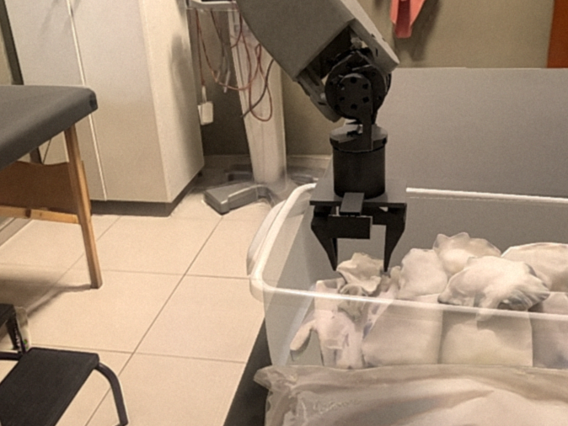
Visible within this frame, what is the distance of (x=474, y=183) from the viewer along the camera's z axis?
120.5 cm

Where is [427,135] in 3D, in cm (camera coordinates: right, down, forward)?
(31.7, -17.0, 144.9)

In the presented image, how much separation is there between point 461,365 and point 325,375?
0.132 m

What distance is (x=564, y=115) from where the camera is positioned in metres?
1.528

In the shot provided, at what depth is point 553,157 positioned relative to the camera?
130.4 centimetres

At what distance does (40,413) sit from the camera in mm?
1545

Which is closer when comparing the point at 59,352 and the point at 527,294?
the point at 527,294

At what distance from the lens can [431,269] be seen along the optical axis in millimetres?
789

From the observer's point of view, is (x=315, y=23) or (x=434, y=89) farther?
(x=434, y=89)

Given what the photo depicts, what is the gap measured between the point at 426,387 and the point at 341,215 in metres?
0.180

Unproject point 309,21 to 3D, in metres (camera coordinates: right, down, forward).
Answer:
(0.026, -0.191, 0.656)

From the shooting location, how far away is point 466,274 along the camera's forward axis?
0.727m

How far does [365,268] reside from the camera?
84.0 centimetres

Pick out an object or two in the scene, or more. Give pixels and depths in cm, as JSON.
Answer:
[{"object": "black step stool", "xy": [45, 369], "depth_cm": 169.2}]

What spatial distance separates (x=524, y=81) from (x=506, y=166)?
64.2 centimetres

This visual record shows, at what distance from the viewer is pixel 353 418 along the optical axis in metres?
0.545

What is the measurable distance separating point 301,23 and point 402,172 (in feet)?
2.156

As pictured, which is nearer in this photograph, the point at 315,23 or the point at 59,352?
the point at 315,23
